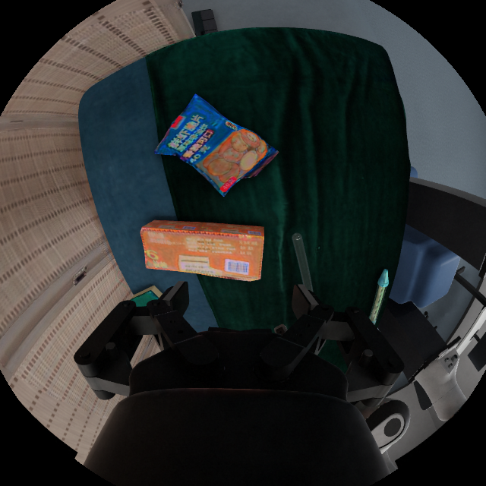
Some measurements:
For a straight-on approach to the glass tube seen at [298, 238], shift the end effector 10.4 centimeters to the right and 1.6 centimeters up.
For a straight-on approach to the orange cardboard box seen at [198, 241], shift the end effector 7.3 centimeters to the left and 1.4 centimeters up.
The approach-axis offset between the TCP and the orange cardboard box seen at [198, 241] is 16.4 centimeters.
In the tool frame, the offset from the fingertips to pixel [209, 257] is 5.5 centimeters to the left, 1.6 centimeters down and 17.1 centimeters forward.
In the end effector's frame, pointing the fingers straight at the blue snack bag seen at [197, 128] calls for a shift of 6.6 centimeters to the left and 19.2 centimeters up.
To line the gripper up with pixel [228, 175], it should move 2.1 centimeters to the left and 12.0 centimeters up.
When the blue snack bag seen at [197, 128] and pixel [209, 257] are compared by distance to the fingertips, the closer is pixel [209, 257].
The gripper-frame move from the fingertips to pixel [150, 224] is 16.7 centimeters to the left, 4.4 centimeters up and 17.5 centimeters forward.
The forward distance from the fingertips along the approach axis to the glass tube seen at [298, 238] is 18.8 centimeters.
